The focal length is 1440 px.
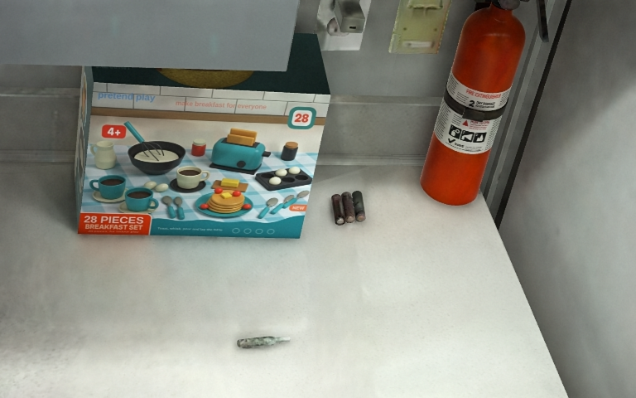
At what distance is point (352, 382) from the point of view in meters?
1.696

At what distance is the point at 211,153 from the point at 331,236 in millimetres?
225

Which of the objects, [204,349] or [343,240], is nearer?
[204,349]

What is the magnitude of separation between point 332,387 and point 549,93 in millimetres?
536

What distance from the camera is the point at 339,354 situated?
1728 millimetres

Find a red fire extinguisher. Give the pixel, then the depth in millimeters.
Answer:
(478, 81), 1850 millimeters

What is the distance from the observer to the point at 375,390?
1.694 m

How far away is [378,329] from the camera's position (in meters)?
1.772

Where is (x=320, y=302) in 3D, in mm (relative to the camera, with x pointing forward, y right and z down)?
(1792, 3, 128)

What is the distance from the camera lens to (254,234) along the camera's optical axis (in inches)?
73.11

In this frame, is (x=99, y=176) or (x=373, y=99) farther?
(x=373, y=99)

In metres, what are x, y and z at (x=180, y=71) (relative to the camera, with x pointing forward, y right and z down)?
(1.707, -0.163, -0.151)

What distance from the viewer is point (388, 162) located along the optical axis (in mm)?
2030

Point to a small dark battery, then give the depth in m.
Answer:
(360, 211), 1.917 m

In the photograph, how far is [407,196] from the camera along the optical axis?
198.1 centimetres

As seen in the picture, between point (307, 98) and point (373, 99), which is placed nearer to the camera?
point (307, 98)

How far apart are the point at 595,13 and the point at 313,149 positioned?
0.395 m

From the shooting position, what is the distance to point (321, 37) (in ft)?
6.182

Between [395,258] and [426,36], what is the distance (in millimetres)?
298
